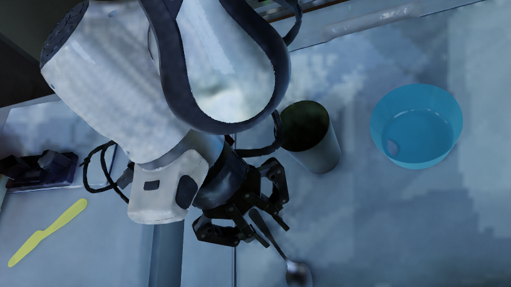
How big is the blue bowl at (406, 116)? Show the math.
True span ≈ 11.7 cm
Opposite edges: (388, 158), (443, 90)
Span in the image = √((443 − 388)² + (158 − 90)²) = 87 px
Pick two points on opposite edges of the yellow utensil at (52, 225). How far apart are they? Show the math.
True span ≈ 17.0 cm
Opposite edges: (8, 261), (86, 199)
Span in the image = √((86 − 8)² + (261 − 199)²) = 100 px
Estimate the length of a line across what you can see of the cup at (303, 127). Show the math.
True span ≈ 11.0 cm
Opposite edges: (295, 102), (319, 174)
Span in the image = √((319 − 295)² + (174 − 102)²) = 76 px
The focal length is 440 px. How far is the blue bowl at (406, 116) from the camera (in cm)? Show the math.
Distance from the camera = focal length × true span / span in the image = 440 × 11.7 / 87 = 59.2 cm
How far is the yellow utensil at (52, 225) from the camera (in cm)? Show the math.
Distance from the camera = focal length × true span / span in the image = 440 × 17.0 / 100 = 74.8 cm
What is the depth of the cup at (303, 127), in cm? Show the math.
Distance from the camera = focal length × true span / span in the image = 440 × 11.0 / 76 = 63.7 cm
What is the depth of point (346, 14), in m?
0.766
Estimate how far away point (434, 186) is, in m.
0.578
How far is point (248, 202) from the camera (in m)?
0.532
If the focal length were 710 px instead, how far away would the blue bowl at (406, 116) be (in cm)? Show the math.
Distance from the camera = focal length × true span / span in the image = 710 × 11.7 / 87 = 95.5 cm
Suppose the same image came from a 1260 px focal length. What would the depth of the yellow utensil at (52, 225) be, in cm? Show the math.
Distance from the camera = focal length × true span / span in the image = 1260 × 17.0 / 100 = 214.2 cm
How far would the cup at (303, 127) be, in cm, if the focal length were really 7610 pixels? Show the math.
Distance from the camera = focal length × true span / span in the image = 7610 × 11.0 / 76 = 1101.4 cm
